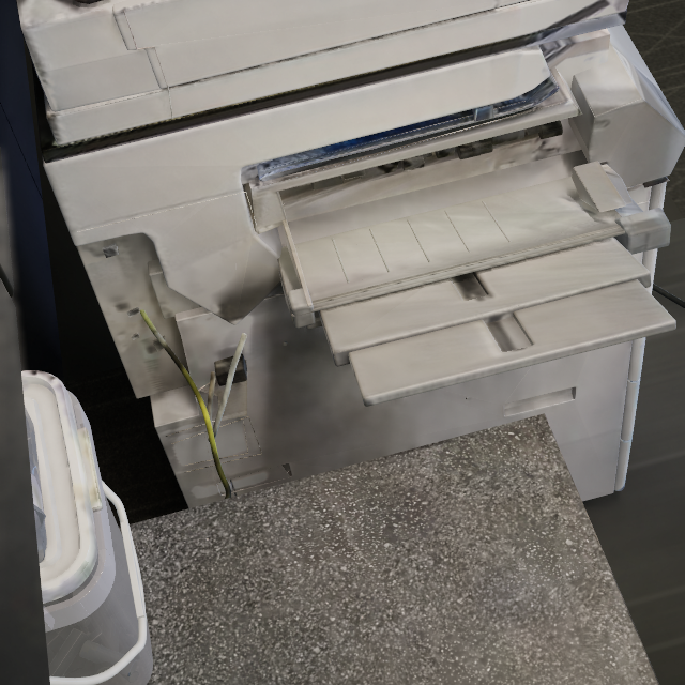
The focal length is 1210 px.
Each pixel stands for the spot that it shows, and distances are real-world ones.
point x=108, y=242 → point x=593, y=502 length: 104 centimeters
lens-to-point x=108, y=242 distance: 133 centimeters
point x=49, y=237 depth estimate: 256 centimeters
